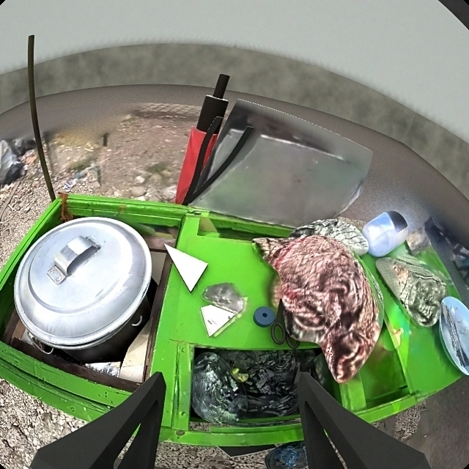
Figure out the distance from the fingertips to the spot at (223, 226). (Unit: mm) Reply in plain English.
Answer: That's about 413 mm.
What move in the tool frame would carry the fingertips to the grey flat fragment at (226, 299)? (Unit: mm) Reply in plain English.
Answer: Measured from the fingertips in the end effector's frame, the grey flat fragment at (226, 299) lies 10 mm to the left, 91 mm down and 220 mm forward.
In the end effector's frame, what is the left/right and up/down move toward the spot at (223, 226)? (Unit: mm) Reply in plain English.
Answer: Aligning the claw with the spot at (223, 226) in the gripper's frame takes 24 mm to the left and 29 mm down.
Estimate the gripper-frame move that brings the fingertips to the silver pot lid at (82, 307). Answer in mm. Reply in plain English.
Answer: The gripper should go 209 mm to the left, 70 mm down and 141 mm forward.
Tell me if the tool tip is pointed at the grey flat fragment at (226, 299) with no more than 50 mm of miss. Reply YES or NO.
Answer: NO
